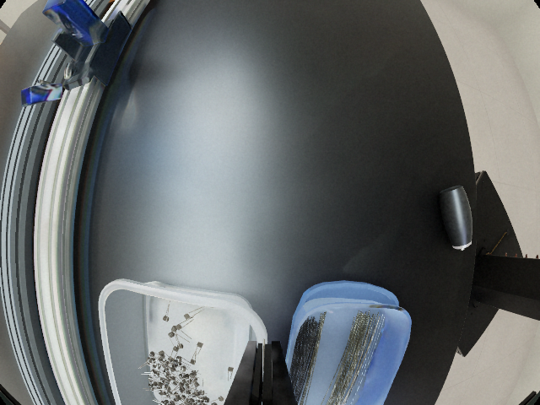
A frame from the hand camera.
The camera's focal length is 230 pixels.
the black barrel-shaped cylinder at 461,234 or point 286,380 in front ... point 286,380
the blue container at 368,393 camera depth (cm) ... 13
camera depth of point 485,174 (cm) ... 62
closer to viewer point 402,345 vs point 295,381 ... point 402,345
point 385,318 range from camera (cm) ... 14
camera range to point 305,359 (cm) ... 14
viewer distance to point 316,317 (cm) ... 15
